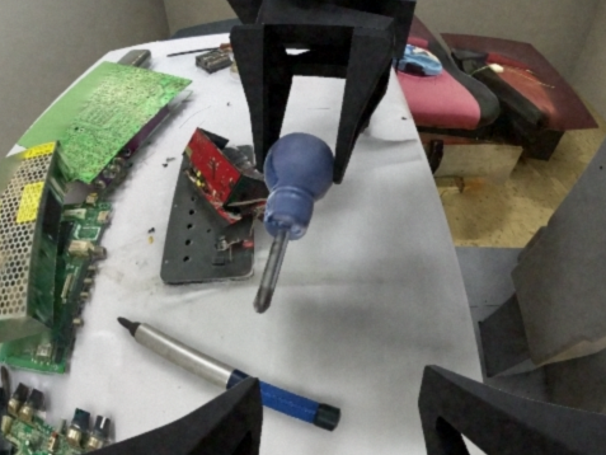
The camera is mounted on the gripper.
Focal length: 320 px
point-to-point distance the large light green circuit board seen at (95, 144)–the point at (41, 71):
133.7 cm
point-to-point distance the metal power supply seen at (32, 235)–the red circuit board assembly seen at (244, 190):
18.7 cm
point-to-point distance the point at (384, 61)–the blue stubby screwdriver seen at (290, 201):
8.0 cm
